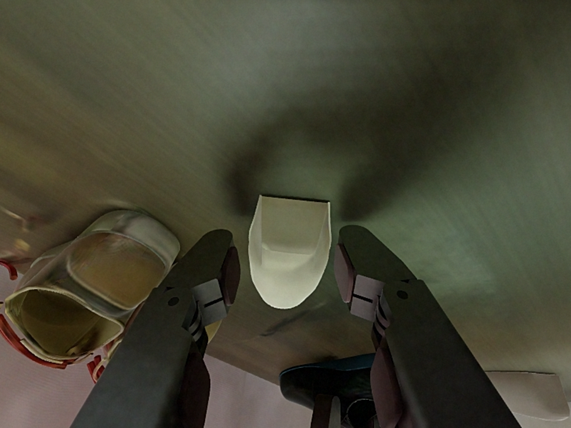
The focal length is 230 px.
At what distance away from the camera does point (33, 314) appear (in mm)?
307

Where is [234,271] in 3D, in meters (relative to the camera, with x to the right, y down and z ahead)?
(-0.032, 0.037, 0.149)

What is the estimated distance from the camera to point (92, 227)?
210 millimetres

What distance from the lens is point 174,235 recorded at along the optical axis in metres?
0.24

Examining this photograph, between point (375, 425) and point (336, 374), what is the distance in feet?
0.33

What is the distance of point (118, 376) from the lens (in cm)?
8.4

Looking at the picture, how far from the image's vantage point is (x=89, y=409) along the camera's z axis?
0.08m

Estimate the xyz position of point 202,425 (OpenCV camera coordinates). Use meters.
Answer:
(-0.033, 0.085, 0.094)

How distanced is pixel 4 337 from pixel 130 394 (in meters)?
0.25

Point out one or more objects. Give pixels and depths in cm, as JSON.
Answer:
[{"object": "brown shoe", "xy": [102, 299], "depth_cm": 18.1}, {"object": "beige shoe tree", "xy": [276, 265], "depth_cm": 17.0}]

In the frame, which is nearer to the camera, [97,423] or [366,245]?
[97,423]

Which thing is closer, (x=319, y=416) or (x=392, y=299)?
(x=392, y=299)

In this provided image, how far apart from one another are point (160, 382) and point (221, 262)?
6.1 cm

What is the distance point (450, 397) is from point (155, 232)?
229 mm

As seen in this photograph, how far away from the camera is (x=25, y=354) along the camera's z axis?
21.1 cm

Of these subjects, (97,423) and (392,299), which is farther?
(392,299)

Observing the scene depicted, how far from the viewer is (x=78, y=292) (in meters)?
0.18

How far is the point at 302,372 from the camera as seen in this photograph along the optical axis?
1.422 ft
